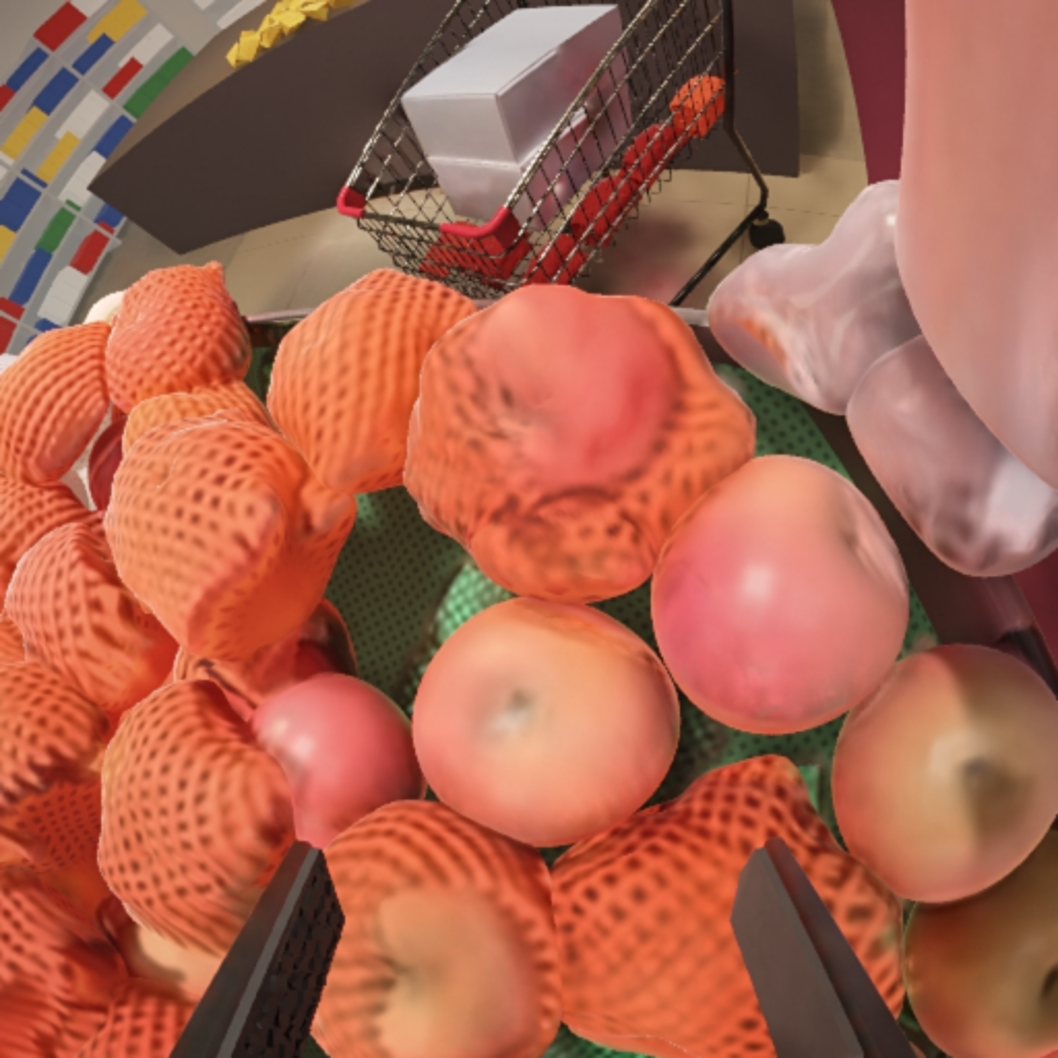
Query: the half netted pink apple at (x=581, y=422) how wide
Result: Roughly 3.4 inches.
